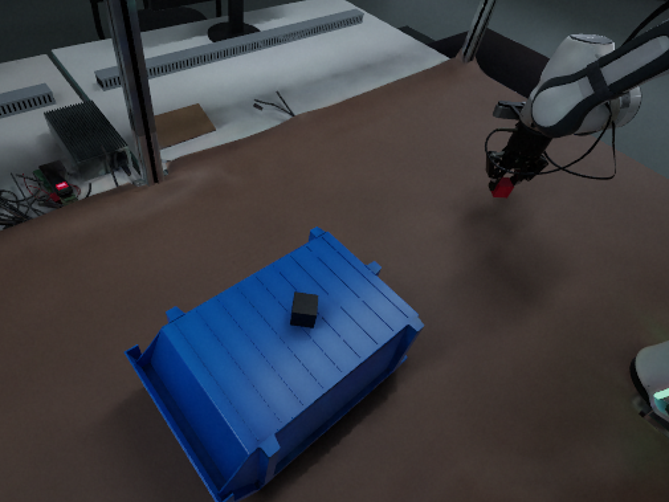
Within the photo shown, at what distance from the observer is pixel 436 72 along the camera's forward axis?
4.865ft

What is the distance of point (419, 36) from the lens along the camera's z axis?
8.553 ft

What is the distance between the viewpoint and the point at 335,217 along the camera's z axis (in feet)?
3.288

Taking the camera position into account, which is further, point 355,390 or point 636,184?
point 636,184

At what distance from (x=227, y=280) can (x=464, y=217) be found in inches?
23.21

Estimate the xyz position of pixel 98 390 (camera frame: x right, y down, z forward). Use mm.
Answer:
(-378, 222, 666)

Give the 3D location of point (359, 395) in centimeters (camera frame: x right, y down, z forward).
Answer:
(3.8, 23.8, 72.9)

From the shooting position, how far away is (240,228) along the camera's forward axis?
93.2cm

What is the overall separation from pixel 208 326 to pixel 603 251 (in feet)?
3.095

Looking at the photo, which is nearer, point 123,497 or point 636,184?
point 123,497

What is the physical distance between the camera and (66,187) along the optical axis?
0.896m

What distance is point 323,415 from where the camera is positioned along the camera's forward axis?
65.3cm

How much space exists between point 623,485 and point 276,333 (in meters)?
0.598

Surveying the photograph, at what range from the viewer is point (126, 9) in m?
0.674

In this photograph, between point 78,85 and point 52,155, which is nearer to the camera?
point 52,155

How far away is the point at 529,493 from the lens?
0.696 meters

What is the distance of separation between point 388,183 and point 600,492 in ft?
2.376

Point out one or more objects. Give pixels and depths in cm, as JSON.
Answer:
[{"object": "blue plastic bin", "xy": [266, 405], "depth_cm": 55.1}, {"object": "black cube", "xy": [300, 315], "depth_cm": 60.7}]
